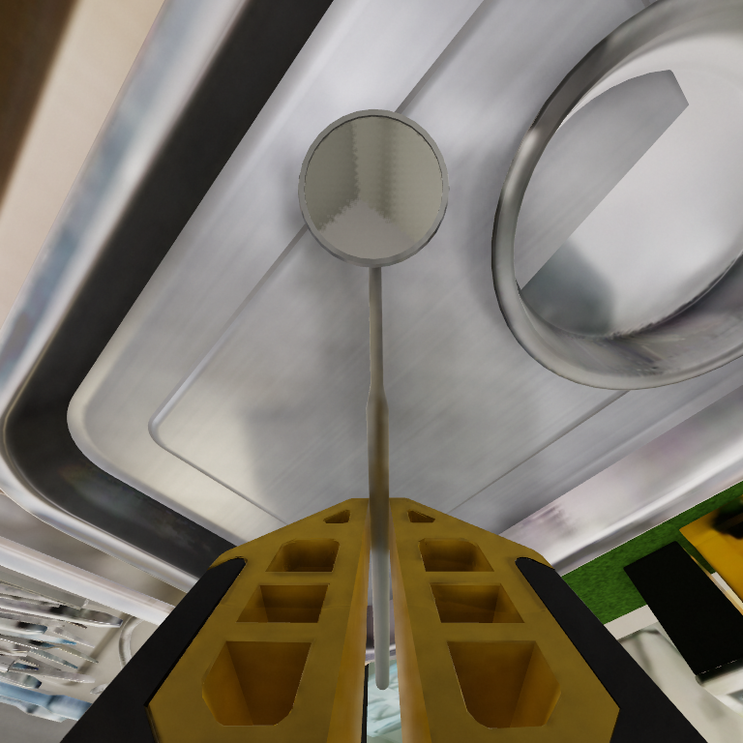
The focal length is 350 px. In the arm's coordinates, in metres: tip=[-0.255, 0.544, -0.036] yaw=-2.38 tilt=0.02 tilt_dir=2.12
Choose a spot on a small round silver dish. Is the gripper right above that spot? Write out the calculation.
Small round silver dish: at (653, 252)
Spot straight below the gripper: (379, 434)
Error right in the image: about 0.076 m
Error up in the image: about 0.061 m
Image right, in the arm's axes = (cos(yaw), sin(yaw)) = (cos(-2.38), sin(-2.38)) = (-0.724, -0.690)
Image up, in the arm's axes = (-sin(yaw), cos(yaw)) = (0.690, -0.724)
Move = error right * image right + error up * image up = 0.076 * (-0.724, -0.690) + 0.061 * (0.690, -0.724) = (-0.013, -0.097) m
Goal = tip + move = (-0.255, 0.544) + (-0.013, -0.097) = (-0.268, 0.447) m
Distance to move = sqrt((-0.013)^2 + (-0.097)^2) = 0.098 m
Lined up (within 0.02 m)? 0.098 >= 0.02, so no
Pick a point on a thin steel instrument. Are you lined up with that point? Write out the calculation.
Thin steel instrument: at (60, 613)
Spot straight below the gripper: (379, 434)
Error right in the image: about -0.151 m
Error up in the image: about -0.096 m
Image right, in the arm's axes = (cos(yaw), sin(yaw)) = (cos(-2.38), sin(-2.38)) = (-0.724, -0.690)
Image up, in the arm's axes = (-sin(yaw), cos(yaw)) = (0.690, -0.724)
Move = error right * image right + error up * image up = -0.151 * (-0.724, -0.690) + (-0.096) * (0.690, -0.724) = (0.043, 0.174) m
Goal = tip + move = (-0.255, 0.544) + (0.043, 0.174) = (-0.212, 0.718) m
Distance to move = sqrt(0.043^2 + 0.174^2) = 0.179 m
Lined up (within 0.02 m)? 0.179 >= 0.02, so no
